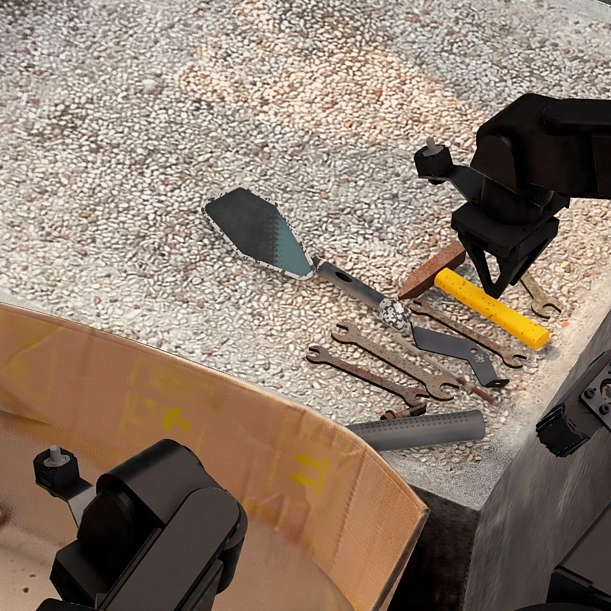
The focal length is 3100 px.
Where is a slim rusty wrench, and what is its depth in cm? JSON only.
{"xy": [469, 334], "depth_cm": 285.6}
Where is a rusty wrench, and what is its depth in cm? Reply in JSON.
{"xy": [357, 339], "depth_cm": 283.6}
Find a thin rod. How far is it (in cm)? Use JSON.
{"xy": [452, 375], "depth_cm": 281.4}
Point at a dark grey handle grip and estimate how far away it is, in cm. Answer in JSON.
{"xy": [399, 429], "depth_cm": 272.6}
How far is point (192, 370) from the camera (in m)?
2.741
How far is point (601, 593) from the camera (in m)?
2.068
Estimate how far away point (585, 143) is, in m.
2.687
